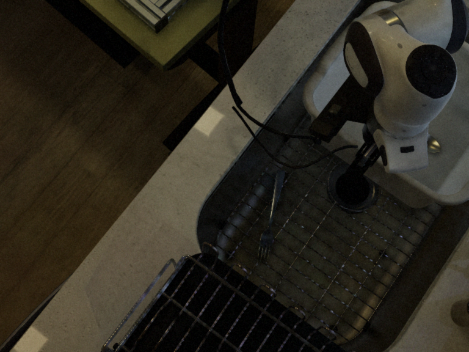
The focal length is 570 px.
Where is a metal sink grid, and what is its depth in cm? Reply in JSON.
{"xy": [367, 323], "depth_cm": 114.3}
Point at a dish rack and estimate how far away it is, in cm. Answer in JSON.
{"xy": [195, 299], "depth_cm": 88.7}
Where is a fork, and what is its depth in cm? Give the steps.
Location: (278, 186)
Opposite edges: (265, 245), (283, 171)
Size in the image = √((283 - 265)² + (245 - 171)²) = 76 px
True size ≈ 16.5 cm
Distance from the camera = focal length × true size / size in the image = 570 × 16.5 / 76 = 123.8 cm
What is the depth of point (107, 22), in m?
1.295
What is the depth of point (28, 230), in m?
1.896
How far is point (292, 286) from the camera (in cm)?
118.9
